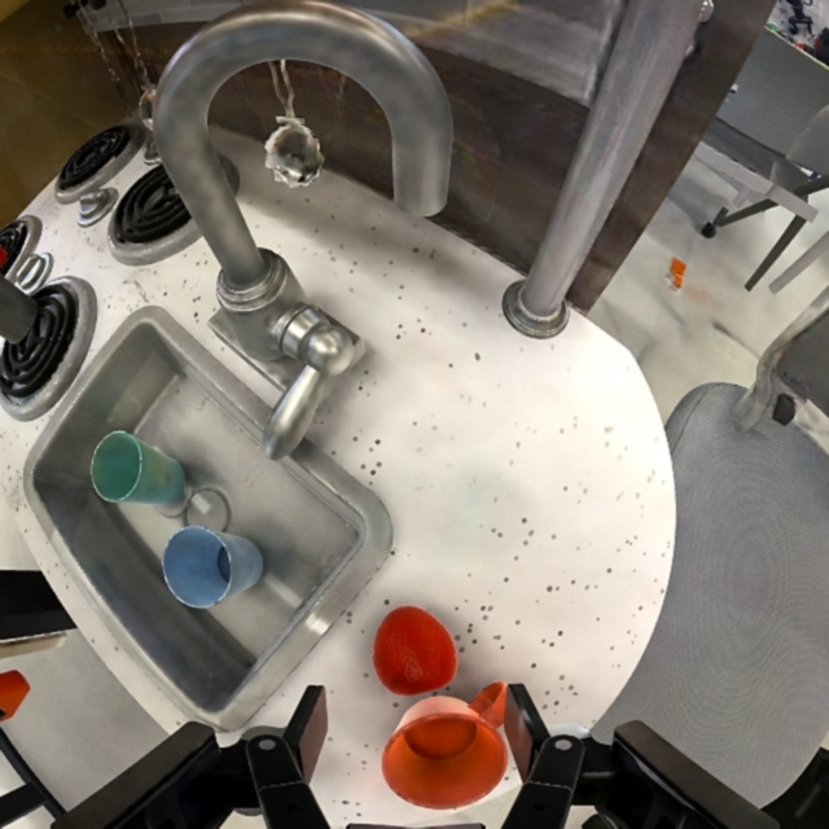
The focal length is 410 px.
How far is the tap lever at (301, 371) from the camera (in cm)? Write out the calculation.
Physical size ~ 6.3 cm
Opposite edges: (263, 433), (331, 325)
Size in the image = sqrt((331 - 263)**2 + (433 - 325)**2) = 128 px
Depth = focal length * physical size / size in the image = 410 * 6.3 / 128 = 20.2 cm
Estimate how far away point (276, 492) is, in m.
0.282
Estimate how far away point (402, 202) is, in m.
0.124
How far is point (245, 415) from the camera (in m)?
0.228
